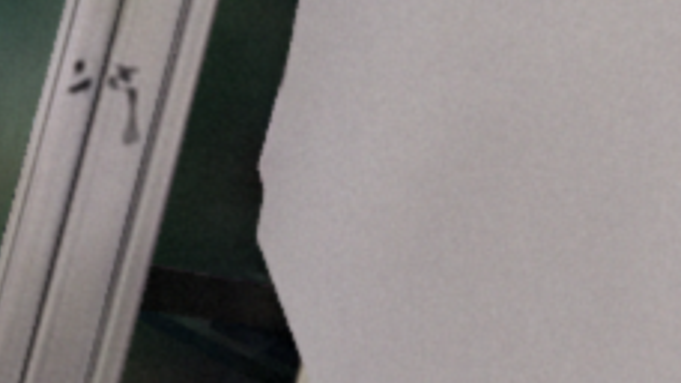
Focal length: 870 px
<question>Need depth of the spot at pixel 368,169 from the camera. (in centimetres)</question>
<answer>37.2 centimetres</answer>
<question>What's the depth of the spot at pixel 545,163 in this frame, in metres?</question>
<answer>0.295 metres</answer>
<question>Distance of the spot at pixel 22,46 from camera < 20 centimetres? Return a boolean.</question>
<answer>false</answer>
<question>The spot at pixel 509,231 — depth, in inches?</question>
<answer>11.9 inches</answer>
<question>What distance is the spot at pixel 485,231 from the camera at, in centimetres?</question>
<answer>31.1 centimetres</answer>
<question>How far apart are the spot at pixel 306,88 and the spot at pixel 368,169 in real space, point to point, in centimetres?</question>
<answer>7.1 centimetres</answer>
